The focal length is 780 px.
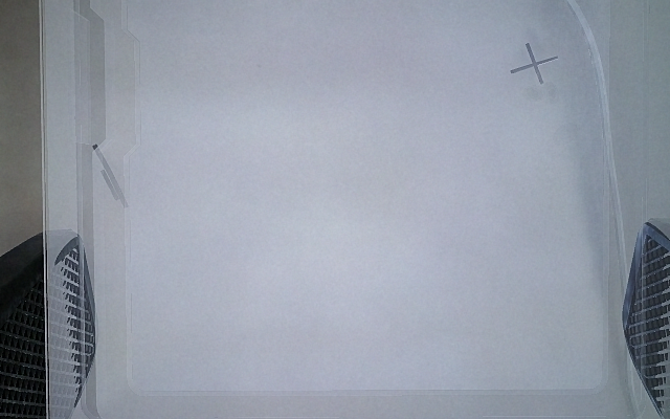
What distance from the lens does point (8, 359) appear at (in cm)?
10.1

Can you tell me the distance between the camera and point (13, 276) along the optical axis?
0.345 ft

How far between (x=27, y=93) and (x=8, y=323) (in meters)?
0.09

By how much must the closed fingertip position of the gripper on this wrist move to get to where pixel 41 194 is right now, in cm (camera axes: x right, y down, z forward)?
(-7.1, -1.4, 4.7)

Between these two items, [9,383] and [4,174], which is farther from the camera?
[4,174]

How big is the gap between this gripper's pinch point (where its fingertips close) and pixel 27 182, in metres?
0.09

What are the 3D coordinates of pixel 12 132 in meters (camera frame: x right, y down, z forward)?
(-0.072, -0.017, 0.172)

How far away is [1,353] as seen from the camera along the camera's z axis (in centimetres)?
9.9

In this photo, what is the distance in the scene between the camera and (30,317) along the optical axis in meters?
0.11

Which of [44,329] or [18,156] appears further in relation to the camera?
[18,156]

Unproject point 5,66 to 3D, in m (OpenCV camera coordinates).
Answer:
(-0.072, -0.031, 0.170)

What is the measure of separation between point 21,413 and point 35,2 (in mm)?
100

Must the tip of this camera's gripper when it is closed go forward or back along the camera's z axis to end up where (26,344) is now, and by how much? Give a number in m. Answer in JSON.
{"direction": "back", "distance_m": 0.023}

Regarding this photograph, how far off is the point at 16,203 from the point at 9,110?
0.068 feet

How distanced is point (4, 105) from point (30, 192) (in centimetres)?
2.0

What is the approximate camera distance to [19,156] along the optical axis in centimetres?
17.3

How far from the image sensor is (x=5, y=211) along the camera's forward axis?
0.17 metres

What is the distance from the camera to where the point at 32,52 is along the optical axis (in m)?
0.17

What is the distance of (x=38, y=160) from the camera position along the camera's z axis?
6.86 inches

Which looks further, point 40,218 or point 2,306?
point 40,218

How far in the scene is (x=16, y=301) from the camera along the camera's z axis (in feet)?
0.33

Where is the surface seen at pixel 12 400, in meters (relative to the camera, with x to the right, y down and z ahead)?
(-0.043, 0.025, 0.103)

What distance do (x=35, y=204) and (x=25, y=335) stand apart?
77 millimetres
